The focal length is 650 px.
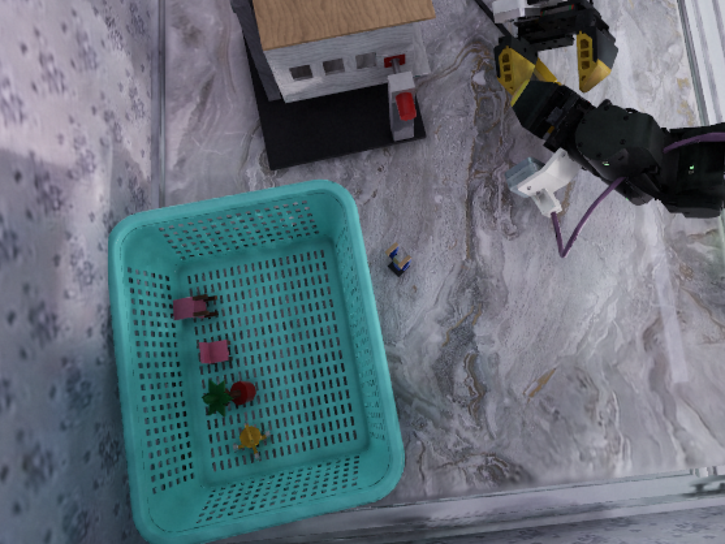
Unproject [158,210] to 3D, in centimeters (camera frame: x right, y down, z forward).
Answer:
(-21.6, -6.9, 73.9)

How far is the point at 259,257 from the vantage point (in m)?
0.831

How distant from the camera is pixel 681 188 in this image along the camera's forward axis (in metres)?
0.597

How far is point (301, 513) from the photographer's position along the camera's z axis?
2.220ft

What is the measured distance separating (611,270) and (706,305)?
12.9 cm

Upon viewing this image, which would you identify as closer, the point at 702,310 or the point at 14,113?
the point at 14,113

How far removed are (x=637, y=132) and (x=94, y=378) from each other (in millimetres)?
570

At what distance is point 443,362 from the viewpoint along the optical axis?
31.40 inches

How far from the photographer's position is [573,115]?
2.239 ft

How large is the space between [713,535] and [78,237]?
718 millimetres

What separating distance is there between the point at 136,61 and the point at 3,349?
1.459 ft

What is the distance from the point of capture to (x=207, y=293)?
2.717 feet

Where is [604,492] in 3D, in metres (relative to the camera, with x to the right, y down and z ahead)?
(0.306, 0.276, 0.805)

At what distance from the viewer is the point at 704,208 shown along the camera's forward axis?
0.587m

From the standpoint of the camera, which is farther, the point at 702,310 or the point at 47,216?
the point at 702,310

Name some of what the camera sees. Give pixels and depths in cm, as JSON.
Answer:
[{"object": "teal plastic basket", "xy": [376, 456], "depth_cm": 73.7}]

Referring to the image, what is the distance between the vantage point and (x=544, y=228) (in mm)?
816

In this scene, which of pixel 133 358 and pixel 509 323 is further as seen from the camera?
pixel 509 323
